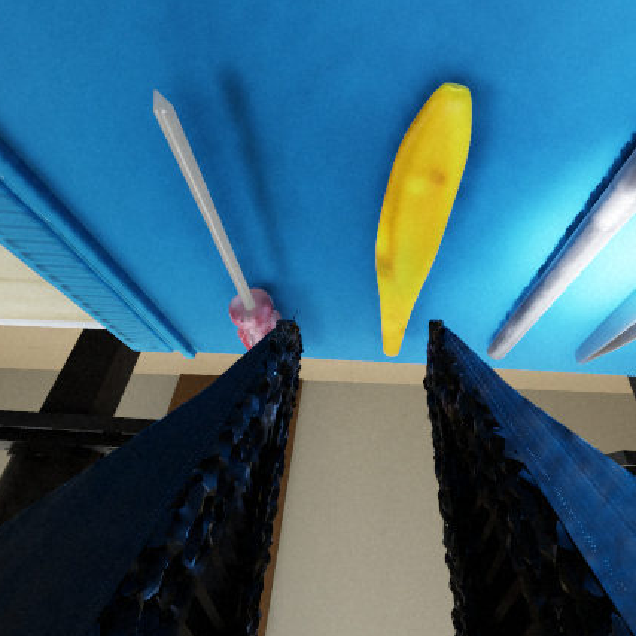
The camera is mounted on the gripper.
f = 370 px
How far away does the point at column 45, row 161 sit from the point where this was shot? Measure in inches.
3.5 inches.
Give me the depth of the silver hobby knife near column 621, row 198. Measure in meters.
0.064 meters.
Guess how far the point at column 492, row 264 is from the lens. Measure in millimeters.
101 millimeters.
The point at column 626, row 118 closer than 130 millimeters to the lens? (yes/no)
Yes.
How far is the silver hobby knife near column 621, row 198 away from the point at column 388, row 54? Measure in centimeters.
5.6 centimeters.
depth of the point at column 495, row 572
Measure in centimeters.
6.5 centimeters.
